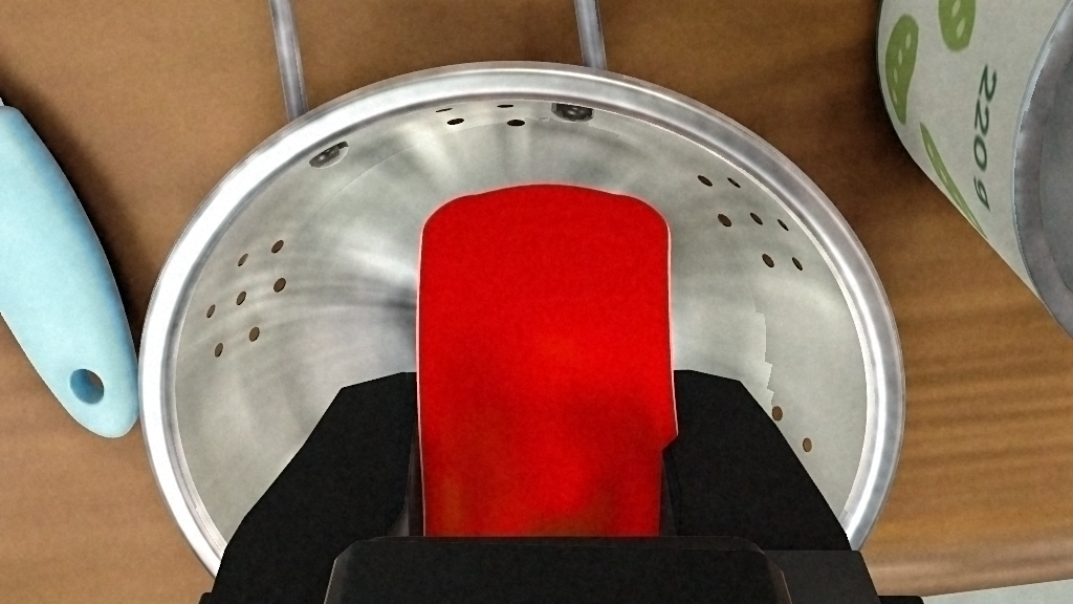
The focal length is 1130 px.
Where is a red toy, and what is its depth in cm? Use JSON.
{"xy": [577, 424], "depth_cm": 11.9}
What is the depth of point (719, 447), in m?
0.121
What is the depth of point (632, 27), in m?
0.164
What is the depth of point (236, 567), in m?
0.099
